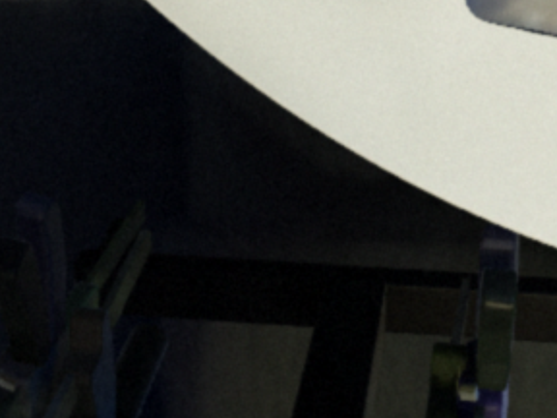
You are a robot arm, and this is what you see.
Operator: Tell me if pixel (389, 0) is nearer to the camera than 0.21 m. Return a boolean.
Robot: false
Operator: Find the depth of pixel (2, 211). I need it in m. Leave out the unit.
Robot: 1.47
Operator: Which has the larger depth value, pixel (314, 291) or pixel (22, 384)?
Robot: pixel (314, 291)
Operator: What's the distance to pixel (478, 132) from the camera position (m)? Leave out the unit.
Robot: 0.54
